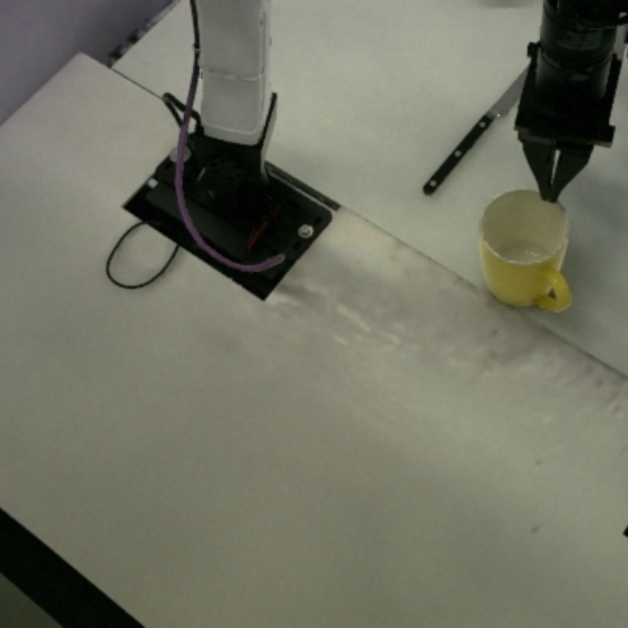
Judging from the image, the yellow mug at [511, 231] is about 11.8 cm long.
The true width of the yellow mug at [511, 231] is 7.7 cm.
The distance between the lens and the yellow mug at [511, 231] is 93.2 cm.
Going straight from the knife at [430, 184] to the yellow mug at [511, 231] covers 11.4 cm.
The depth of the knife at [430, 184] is 99.5 cm.
